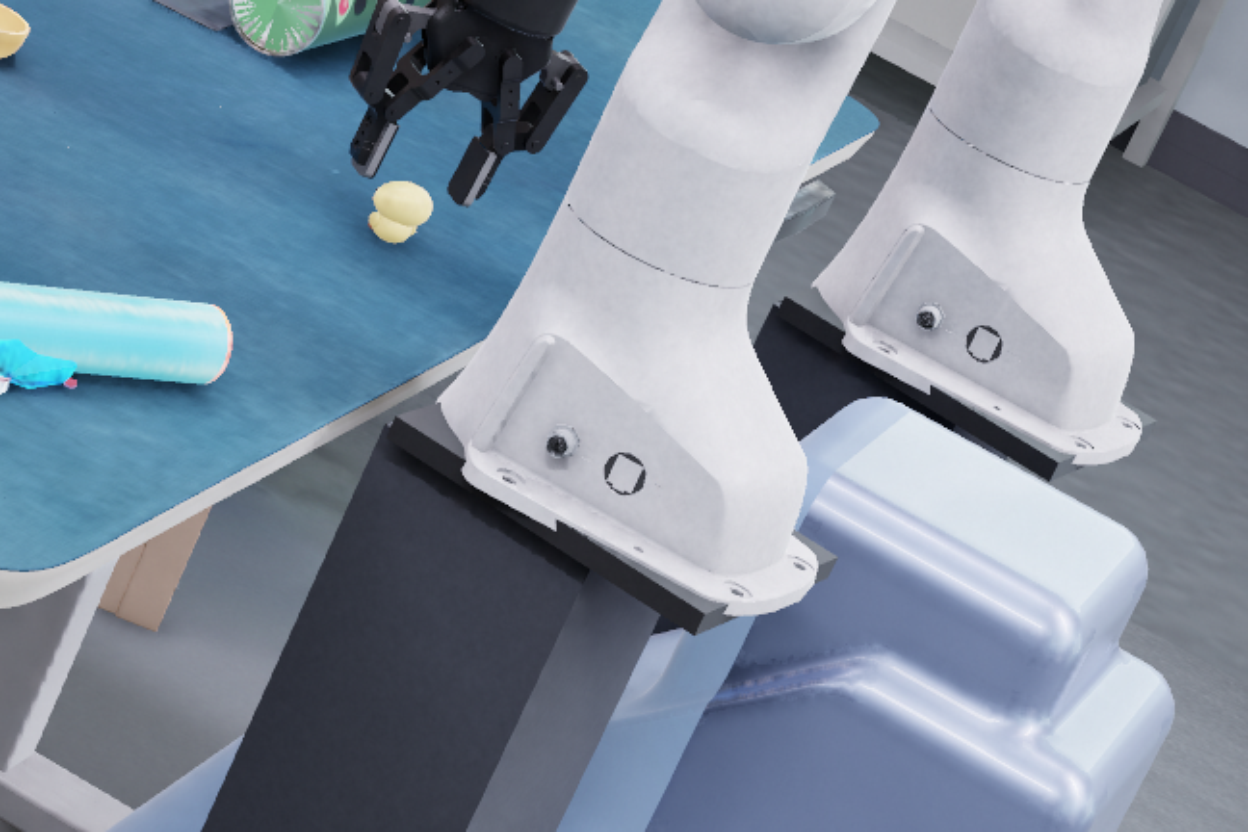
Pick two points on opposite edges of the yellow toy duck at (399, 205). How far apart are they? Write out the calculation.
True span: about 3.7 cm
Edge pixels: (375, 233), (417, 186)
Span in pixels = sqrt((417 - 375)^2 + (233 - 186)^2) = 63 px
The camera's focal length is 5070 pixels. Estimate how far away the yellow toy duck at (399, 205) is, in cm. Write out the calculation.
Distance = focal length * true span / span in pixels = 5070 * 3.7 / 63 = 297.8 cm
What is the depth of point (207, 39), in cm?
314.1
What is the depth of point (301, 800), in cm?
276.5
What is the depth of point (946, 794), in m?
2.829
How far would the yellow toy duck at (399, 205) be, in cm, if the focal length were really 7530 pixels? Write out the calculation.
Distance = focal length * true span / span in pixels = 7530 * 3.7 / 63 = 442.2 cm
